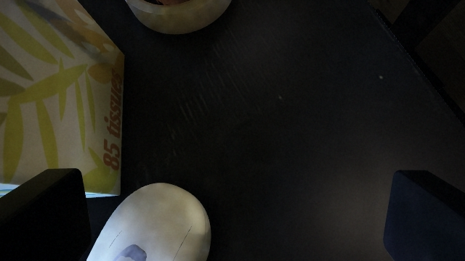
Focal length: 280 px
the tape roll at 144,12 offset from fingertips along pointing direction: 6.0 inches
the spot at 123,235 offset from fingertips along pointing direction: 2.5 inches
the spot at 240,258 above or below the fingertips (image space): below
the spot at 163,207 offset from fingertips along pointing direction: 2.9 inches
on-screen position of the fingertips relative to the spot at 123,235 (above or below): above
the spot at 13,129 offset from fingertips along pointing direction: 1.4 inches
